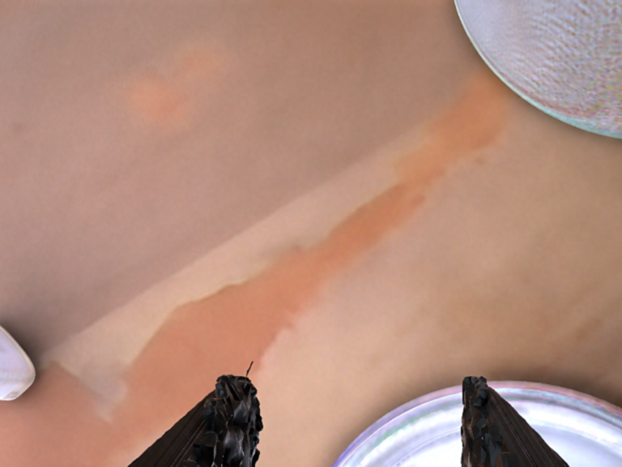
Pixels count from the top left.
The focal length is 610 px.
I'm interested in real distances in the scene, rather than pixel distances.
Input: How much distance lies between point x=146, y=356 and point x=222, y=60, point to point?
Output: 13.9 centimetres
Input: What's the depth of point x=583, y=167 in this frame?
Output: 26.2 centimetres
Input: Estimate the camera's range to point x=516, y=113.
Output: 27.1 centimetres
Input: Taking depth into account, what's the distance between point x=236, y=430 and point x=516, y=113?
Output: 22.5 centimetres
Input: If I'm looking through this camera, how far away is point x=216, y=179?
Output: 27.2 centimetres
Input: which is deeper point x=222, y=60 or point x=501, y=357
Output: point x=222, y=60
